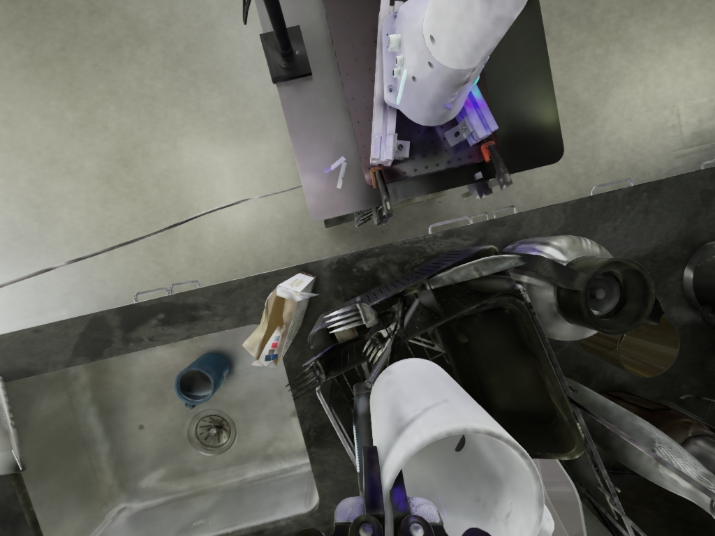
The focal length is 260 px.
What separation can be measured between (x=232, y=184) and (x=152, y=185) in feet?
1.275

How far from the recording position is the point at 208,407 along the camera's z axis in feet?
2.070

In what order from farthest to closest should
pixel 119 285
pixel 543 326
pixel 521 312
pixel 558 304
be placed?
1. pixel 119 285
2. pixel 543 326
3. pixel 558 304
4. pixel 521 312

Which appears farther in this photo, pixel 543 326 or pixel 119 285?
pixel 119 285

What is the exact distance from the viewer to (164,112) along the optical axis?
125.1cm

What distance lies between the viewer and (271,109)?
1271 mm

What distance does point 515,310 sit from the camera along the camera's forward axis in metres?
0.323

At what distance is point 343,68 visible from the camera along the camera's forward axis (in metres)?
0.546

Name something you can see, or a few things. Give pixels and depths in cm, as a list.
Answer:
- blue mug (212, 364): 56.4 cm
- fork (322, 368): 31.6 cm

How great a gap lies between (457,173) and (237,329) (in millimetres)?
632

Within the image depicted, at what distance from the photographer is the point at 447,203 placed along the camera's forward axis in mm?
1338

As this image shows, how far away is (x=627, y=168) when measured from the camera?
1.367 meters

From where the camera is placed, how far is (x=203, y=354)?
599mm

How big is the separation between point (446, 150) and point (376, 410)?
0.568 meters

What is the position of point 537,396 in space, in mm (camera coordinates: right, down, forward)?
(232, 166, 331)

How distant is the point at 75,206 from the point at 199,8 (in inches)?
44.56

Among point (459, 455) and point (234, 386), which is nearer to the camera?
point (459, 455)

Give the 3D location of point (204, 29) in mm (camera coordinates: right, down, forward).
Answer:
(-731, -1143, 1234)
